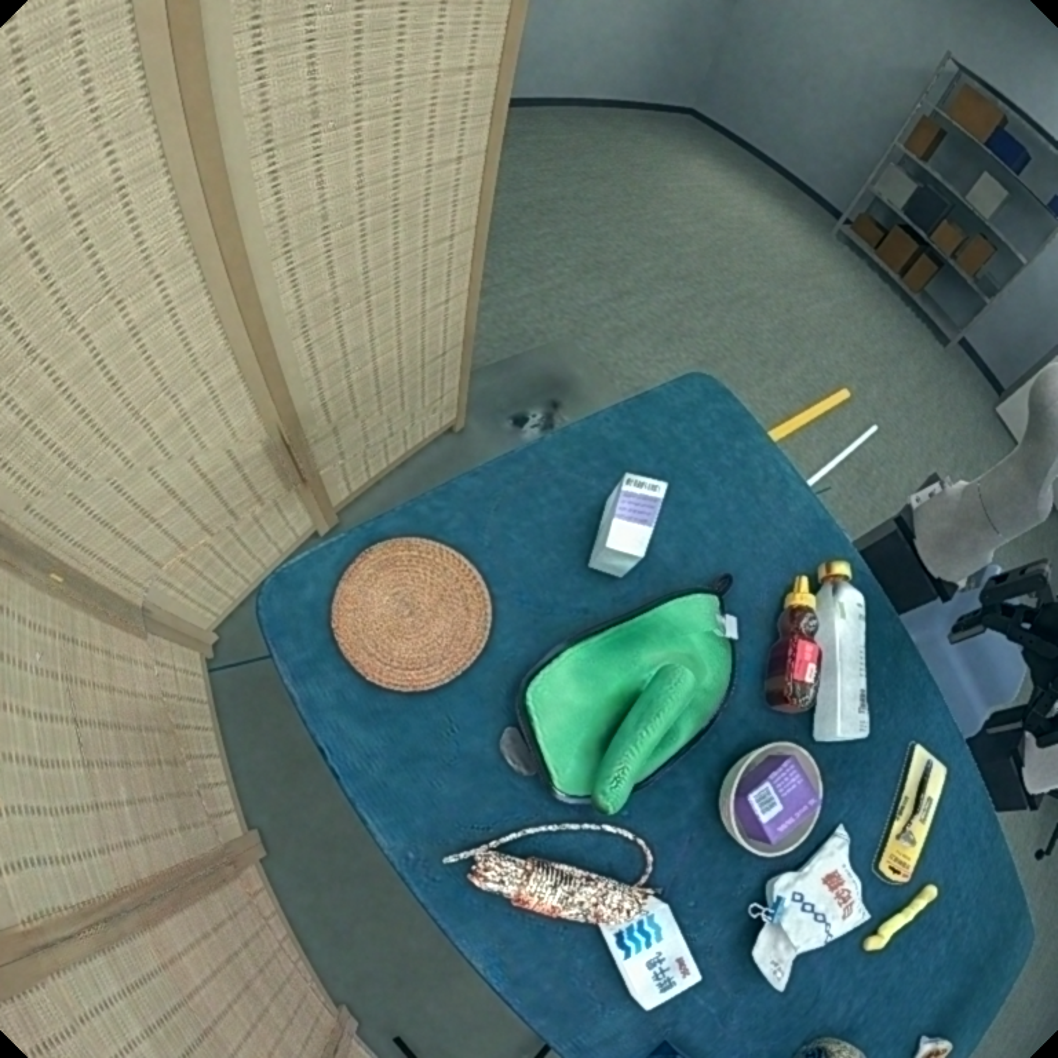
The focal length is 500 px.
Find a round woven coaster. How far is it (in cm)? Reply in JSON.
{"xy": [387, 591], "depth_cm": 47.8}
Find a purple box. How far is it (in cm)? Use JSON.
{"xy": [770, 806], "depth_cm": 38.4}
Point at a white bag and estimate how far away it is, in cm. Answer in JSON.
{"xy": [810, 912], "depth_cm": 36.2}
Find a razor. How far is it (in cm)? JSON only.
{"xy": [909, 805], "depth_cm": 46.2}
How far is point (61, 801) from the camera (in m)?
0.373
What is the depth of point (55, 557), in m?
0.513
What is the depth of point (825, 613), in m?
0.525
